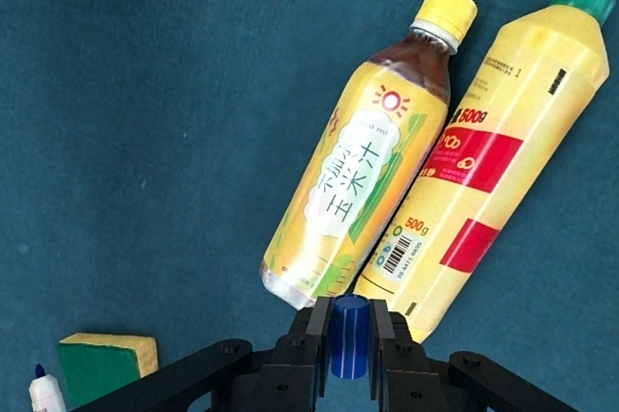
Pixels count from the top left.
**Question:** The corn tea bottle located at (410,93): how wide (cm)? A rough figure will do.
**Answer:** 6

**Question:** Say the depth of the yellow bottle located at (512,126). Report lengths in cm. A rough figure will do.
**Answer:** 19

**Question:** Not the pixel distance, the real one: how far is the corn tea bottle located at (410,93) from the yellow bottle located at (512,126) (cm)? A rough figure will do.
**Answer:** 5

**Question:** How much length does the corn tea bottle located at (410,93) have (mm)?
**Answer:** 184

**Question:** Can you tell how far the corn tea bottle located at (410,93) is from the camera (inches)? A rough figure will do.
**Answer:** 8

